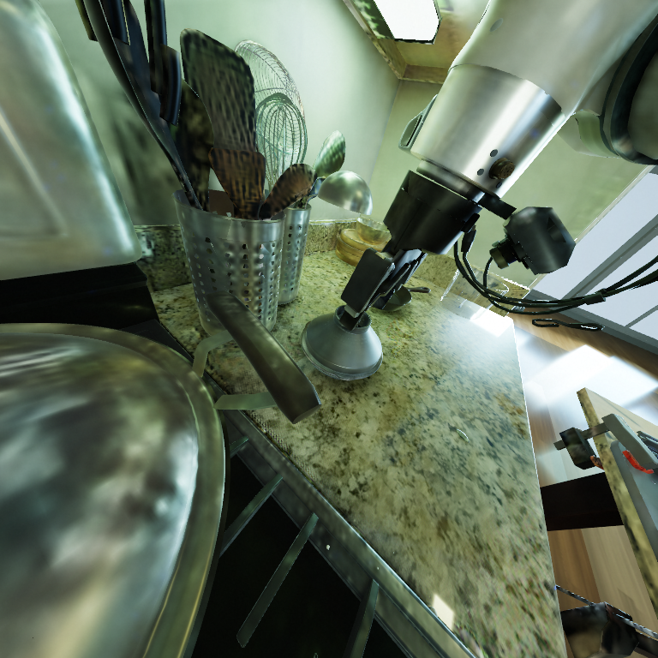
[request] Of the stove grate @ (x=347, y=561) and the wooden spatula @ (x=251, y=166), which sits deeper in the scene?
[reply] The wooden spatula
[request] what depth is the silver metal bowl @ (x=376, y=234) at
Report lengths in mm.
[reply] Approximately 611 mm
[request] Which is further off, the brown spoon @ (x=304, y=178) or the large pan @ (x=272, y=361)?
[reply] The brown spoon
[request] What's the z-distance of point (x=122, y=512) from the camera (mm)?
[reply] Approximately 82 mm
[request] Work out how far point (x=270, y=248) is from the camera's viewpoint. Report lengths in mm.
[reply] Approximately 242 mm
